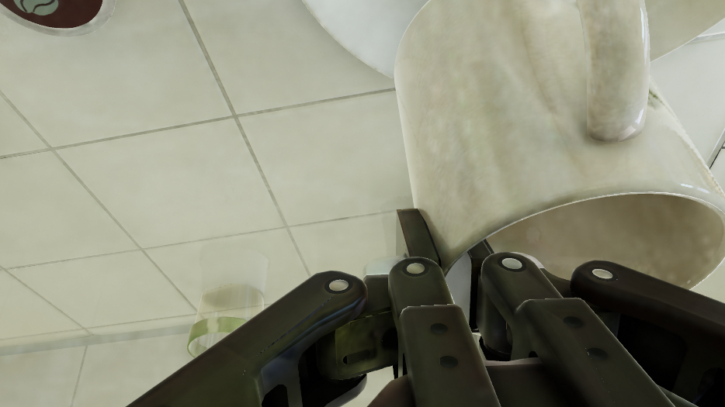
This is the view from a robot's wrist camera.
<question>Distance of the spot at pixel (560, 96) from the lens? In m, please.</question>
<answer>About 0.137 meters.</answer>
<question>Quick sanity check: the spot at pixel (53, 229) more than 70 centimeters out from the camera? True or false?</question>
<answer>False.</answer>
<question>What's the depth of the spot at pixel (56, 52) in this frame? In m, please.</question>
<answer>About 0.257 meters.</answer>
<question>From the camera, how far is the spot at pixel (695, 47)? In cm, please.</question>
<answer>About 28.1 centimeters.</answer>
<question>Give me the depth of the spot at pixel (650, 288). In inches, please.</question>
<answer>About 4.4 inches.</answer>
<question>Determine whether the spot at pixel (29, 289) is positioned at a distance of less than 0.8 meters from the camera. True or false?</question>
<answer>True.</answer>
